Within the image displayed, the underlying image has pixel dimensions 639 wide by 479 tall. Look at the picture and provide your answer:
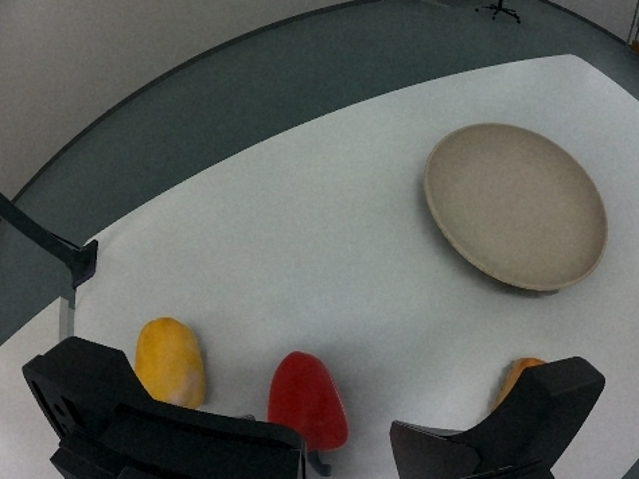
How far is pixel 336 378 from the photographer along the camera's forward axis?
8.92 inches

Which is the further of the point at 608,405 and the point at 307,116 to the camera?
the point at 307,116

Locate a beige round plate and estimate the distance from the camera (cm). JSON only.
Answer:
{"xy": [497, 180], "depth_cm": 28.4}

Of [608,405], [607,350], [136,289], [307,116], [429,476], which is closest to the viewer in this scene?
[429,476]

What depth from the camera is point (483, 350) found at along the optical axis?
0.208 m

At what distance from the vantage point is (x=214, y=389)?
241 mm

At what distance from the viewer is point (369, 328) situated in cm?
24.3

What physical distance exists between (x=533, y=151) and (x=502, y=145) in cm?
4.4

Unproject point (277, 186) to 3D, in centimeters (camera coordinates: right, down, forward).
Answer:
(-5.2, -6.6, 35.5)

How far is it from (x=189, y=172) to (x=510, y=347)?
196.8cm

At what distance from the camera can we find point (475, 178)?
29.2 cm

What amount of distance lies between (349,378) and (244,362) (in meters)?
0.100

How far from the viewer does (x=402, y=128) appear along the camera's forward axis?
36.4cm

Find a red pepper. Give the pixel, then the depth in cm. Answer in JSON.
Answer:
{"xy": [319, 413], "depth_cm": 16.9}

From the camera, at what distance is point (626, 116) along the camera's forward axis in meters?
0.296

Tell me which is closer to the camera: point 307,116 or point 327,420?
point 327,420

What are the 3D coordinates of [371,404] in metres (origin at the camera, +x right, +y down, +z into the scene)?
(0.043, 0.136, 0.209)

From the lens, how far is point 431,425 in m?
0.188

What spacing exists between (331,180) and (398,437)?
282 millimetres
